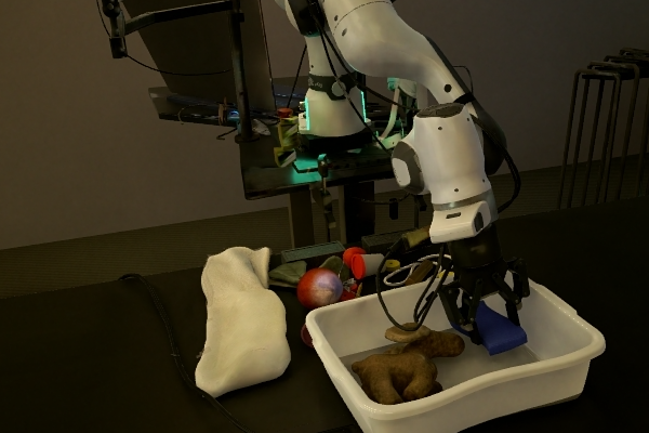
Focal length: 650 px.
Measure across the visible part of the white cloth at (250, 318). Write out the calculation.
True size ≈ 13.8 cm
Endpoints: (206, 324), (285, 314)
Apparent size = √((285 - 206)² + (324 - 314)²) = 80 px
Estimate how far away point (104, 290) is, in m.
1.258
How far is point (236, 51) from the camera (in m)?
1.634
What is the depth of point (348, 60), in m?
1.063
